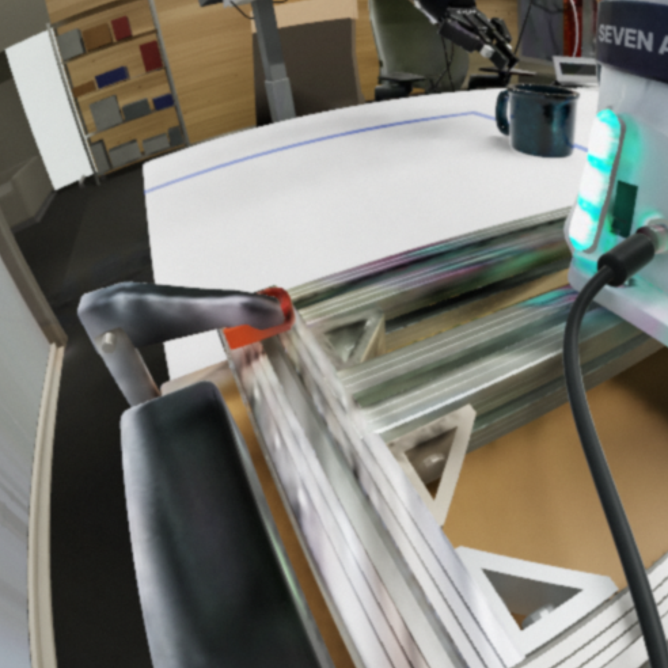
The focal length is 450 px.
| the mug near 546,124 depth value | 52cm |
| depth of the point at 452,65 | 180cm |
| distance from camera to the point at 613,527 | 10cm |
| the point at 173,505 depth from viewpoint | 13cm |
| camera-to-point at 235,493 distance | 13cm |
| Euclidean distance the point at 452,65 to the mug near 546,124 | 163cm |
